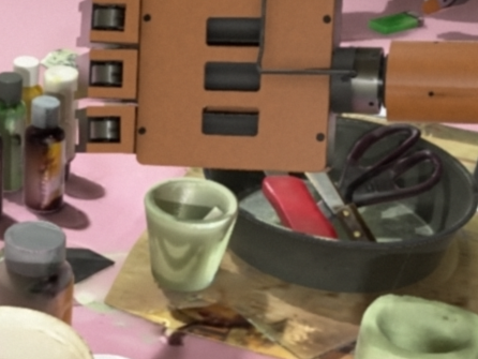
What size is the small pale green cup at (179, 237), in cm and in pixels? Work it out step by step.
Actual size ≈ 9.3 cm
Endpoints: (164, 286), (199, 179)
Apparent size = sqrt((199 - 164)^2 + (286 - 179)^2) = 113 px
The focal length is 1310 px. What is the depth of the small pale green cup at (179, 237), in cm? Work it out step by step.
Distance = focal length * actual size / apparent size = 1310 * 9.3 / 113 = 107.8 cm
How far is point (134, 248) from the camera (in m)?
1.111
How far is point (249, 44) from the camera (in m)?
0.854
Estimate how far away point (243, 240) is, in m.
1.078
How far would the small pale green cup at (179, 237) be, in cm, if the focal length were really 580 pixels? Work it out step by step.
Distance = focal length * actual size / apparent size = 580 * 9.3 / 113 = 47.7 cm
